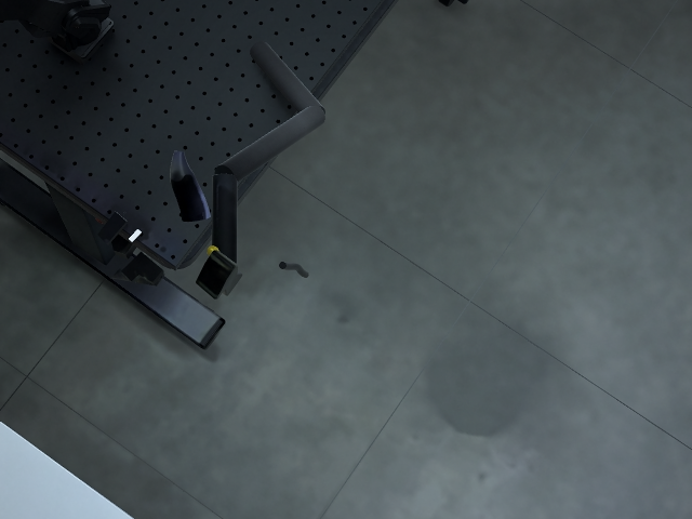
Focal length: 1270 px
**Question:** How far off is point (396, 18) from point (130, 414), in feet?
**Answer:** 3.1 feet

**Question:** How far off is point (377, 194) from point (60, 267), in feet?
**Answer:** 2.0 feet

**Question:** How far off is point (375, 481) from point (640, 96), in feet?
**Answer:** 3.1 feet

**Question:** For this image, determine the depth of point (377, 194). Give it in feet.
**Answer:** 8.1 feet

